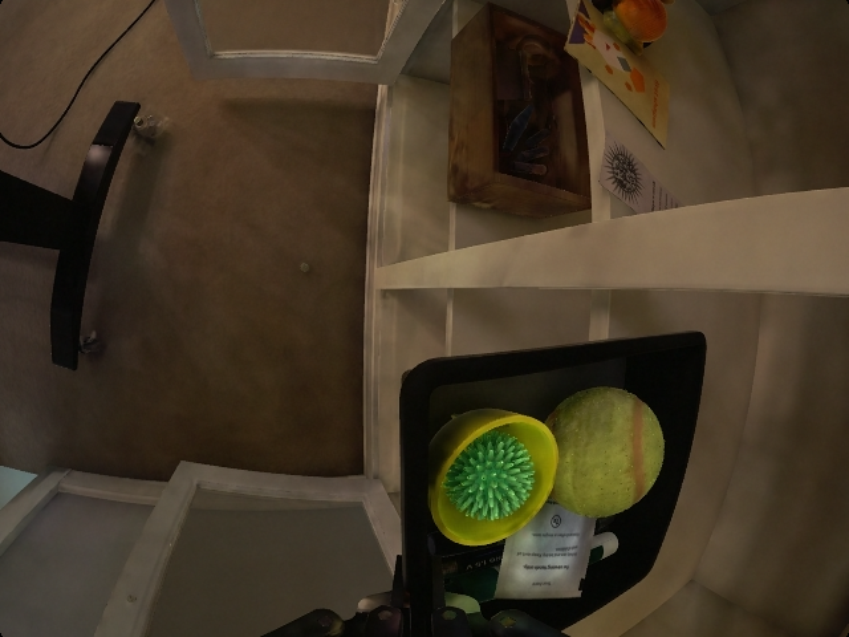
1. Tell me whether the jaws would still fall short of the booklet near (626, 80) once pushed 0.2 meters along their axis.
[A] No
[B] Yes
[A]
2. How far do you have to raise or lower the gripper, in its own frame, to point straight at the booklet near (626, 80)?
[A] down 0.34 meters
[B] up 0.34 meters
[B]
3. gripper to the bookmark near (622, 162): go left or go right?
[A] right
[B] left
[A]
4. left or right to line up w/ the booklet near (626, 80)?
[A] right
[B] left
[A]
